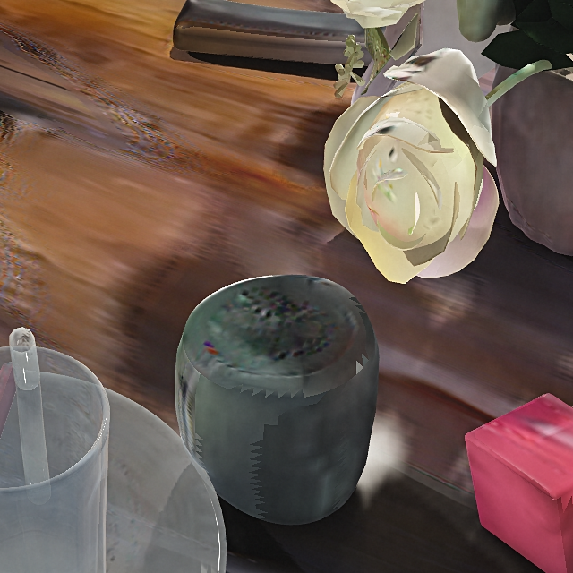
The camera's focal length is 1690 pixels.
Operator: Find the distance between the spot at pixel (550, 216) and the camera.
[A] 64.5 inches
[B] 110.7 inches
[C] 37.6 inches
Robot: C
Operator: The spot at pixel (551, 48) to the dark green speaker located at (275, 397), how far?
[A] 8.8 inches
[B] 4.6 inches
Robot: A
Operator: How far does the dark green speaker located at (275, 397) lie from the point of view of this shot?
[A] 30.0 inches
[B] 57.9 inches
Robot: A
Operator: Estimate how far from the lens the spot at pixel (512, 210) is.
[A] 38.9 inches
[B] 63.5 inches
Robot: A
